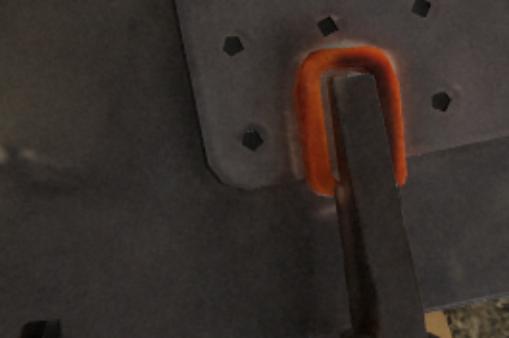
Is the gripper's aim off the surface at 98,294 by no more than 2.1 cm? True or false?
false
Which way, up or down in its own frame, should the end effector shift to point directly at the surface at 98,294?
Move down.
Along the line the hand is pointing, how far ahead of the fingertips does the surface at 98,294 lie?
I'd say 8.2 cm.
